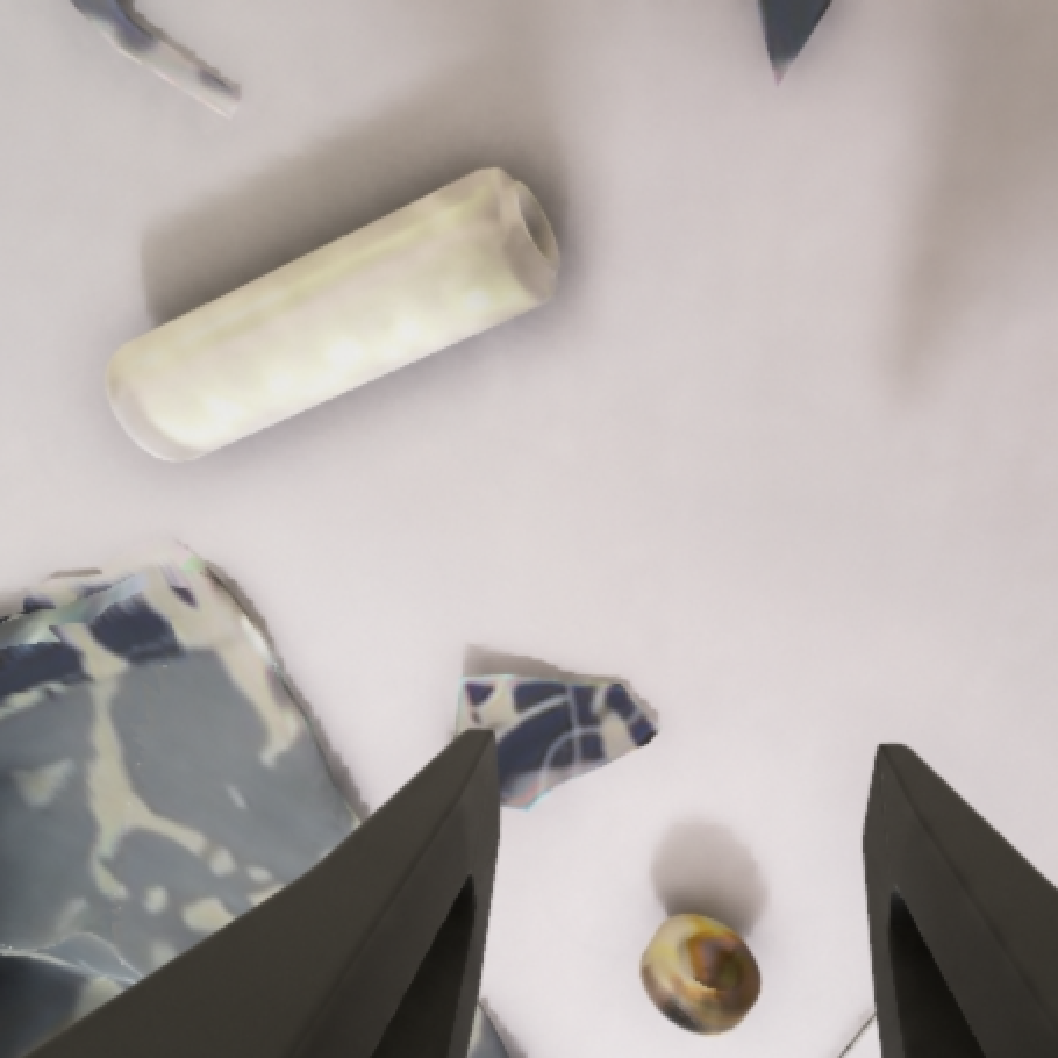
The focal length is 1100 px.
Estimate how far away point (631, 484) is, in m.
0.146
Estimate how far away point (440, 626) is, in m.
0.159
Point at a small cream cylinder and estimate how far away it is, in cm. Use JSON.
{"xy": [431, 261], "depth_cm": 12.1}
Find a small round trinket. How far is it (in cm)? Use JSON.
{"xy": [701, 949], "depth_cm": 16.9}
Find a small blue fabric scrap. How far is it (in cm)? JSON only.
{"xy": [547, 754], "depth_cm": 16.3}
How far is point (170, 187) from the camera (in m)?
0.138
